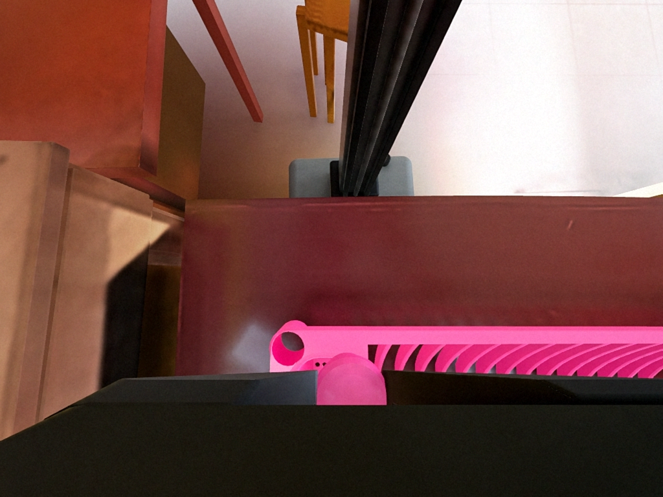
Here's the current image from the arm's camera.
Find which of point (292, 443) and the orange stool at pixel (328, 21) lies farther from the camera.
orange stool at pixel (328, 21)
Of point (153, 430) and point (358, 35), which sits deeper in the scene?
point (358, 35)
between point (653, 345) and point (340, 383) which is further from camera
point (653, 345)
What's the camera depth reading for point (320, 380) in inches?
3.3
